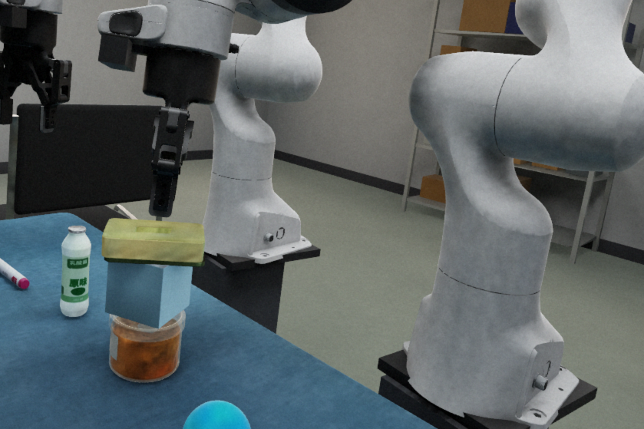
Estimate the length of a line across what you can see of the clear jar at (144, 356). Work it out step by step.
True span ≈ 7.8 cm
Edge pixels: (109, 355), (179, 357)
Span in pixels = √((179 - 109)² + (357 - 355)²) = 70 px
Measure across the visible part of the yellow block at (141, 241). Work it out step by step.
True span ≈ 10.7 cm
Edge pixels: (102, 239), (204, 245)
Span in pixels = √((204 - 102)² + (245 - 239)²) = 102 px
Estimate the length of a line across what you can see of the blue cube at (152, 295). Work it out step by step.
True span ≈ 9.6 cm
Edge pixels: (105, 293), (189, 298)
Span in pixels = √((189 - 105)² + (298 - 293)²) = 84 px
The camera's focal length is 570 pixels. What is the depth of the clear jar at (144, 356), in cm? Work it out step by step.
Distance from the camera = focal length × true span / span in pixels = 570 × 7.8 / 70 = 63.5 cm
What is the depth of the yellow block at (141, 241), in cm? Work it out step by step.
Distance from the camera = focal length × true span / span in pixels = 570 × 10.7 / 102 = 59.8 cm
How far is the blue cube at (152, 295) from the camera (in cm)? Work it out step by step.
Distance from the camera = focal length × true span / span in pixels = 570 × 9.6 / 84 = 65.1 cm
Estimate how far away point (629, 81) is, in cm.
52.0
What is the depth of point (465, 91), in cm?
61.1
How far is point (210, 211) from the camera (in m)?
1.03
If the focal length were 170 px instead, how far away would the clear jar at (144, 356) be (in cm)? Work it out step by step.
Distance from the camera = focal length × true span / span in pixels = 170 × 7.8 / 70 = 18.9 cm
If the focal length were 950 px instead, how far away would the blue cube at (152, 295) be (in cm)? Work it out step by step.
Distance from the camera = focal length × true span / span in pixels = 950 × 9.6 / 84 = 108.6 cm
